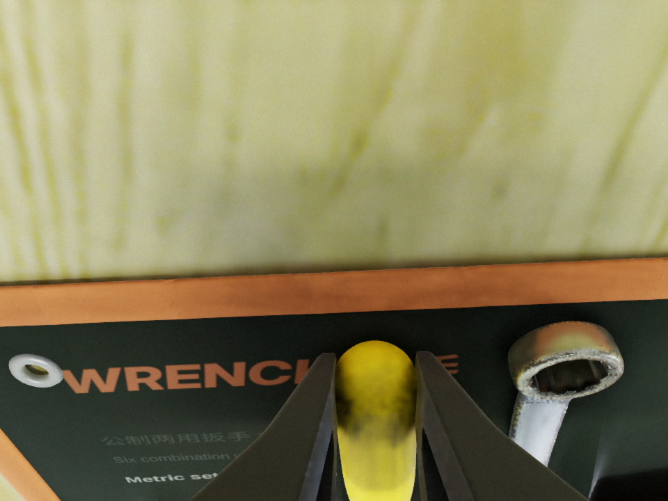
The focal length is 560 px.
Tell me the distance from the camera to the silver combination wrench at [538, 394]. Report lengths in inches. 4 inches
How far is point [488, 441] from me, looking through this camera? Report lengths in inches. 3 inches
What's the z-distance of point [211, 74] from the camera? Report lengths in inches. 3 inches
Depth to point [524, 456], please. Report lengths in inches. 3 inches
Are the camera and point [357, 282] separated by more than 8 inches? no
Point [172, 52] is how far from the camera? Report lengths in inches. 3 inches
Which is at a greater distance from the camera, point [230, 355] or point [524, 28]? point [230, 355]
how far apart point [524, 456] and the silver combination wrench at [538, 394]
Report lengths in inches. 2 inches
